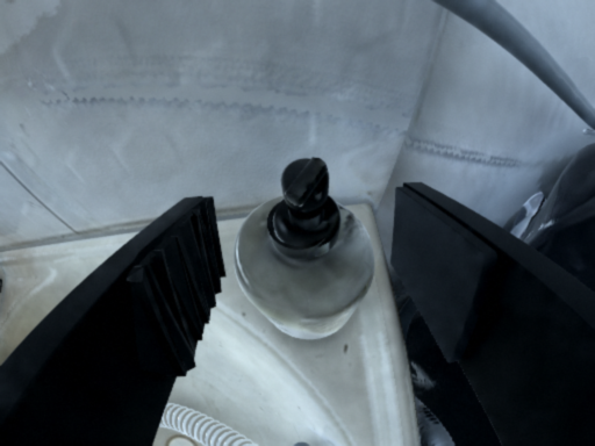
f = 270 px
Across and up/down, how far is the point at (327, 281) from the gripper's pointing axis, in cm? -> Right by 1.0 centimetres and down by 3.0 centimetres.
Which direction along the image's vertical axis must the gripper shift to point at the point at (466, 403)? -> Down.
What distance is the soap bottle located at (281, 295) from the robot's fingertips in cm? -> 4.1 centimetres.
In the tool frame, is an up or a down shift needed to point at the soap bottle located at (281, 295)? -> Down.
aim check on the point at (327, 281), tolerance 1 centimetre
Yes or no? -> No.
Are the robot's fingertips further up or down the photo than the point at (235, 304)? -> Up.
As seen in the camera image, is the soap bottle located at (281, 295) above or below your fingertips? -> Below.
